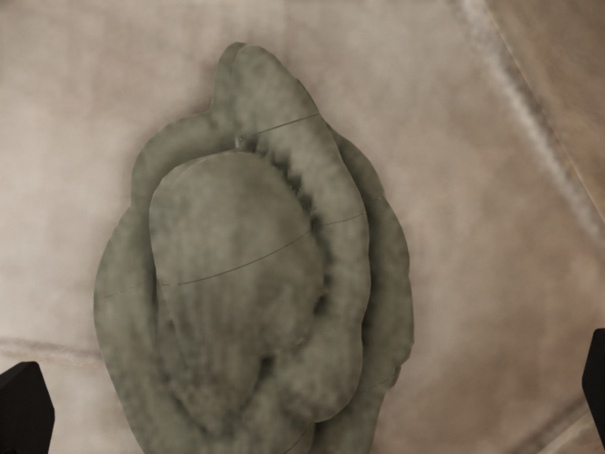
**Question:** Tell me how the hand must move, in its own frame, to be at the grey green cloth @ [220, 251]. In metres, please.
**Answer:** Shift 0.018m to the left, 0.015m up and 0.018m forward.

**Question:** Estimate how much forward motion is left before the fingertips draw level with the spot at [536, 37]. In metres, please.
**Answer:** The spot at [536, 37]: 0.101m.

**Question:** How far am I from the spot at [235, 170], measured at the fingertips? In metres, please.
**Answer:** I estimate 0.044m.

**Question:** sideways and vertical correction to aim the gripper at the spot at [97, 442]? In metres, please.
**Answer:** Adjust 0.063m to the left and 0.068m down.

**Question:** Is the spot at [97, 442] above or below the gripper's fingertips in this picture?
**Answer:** The spot at [97, 442] appears below the gripper's fingertips in the picture.

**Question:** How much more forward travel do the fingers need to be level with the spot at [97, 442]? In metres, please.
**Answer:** 0.044m along the approach axis.

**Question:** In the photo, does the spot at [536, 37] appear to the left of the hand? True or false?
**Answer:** false

